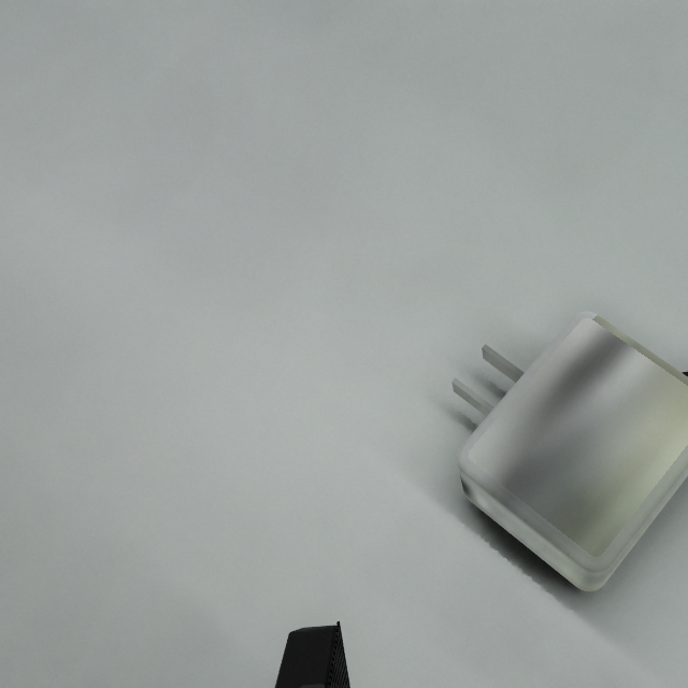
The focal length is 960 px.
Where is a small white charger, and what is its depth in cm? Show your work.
Position in the image: (579, 419)
Edge pixels: (497, 522), (636, 341)
Apparent size = √((636 − 497)² + (522 − 341)²) = 228 px
True size ≈ 5.7 cm
Depth = focal length × true size / apparent size = 960 × 5.7 / 228 = 24.0 cm
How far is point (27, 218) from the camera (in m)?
0.306
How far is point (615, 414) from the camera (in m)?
0.233
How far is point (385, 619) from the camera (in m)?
0.247
